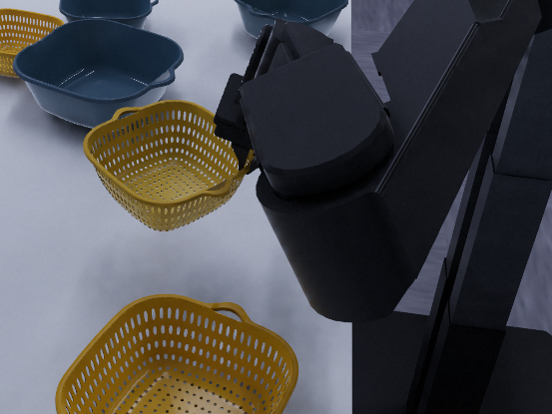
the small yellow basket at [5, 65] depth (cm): 131.7
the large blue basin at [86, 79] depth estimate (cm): 136.2
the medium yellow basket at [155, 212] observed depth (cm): 90.0
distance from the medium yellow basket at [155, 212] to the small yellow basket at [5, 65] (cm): 55.1
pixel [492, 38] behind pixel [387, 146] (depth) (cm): 12.4
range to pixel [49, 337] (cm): 94.6
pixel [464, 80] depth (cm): 57.9
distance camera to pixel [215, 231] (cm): 110.4
